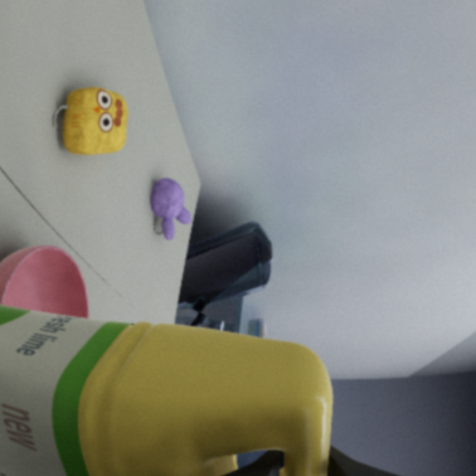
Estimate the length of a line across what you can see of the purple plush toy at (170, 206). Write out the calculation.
True size ≈ 9.8 cm
Opposite edges: (166, 177), (174, 234)
Size in pixels = √((174 - 166)² + (234 - 177)²) = 58 px
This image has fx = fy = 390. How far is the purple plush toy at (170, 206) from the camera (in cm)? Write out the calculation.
Distance from the camera = focal length × true size / size in pixels = 390 × 9.8 / 58 = 65.9 cm
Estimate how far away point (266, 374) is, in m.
0.110
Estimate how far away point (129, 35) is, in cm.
51.0
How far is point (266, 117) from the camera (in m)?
0.762
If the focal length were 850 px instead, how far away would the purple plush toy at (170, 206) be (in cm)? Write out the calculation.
Distance from the camera = focal length × true size / size in pixels = 850 × 9.8 / 58 = 143.6 cm
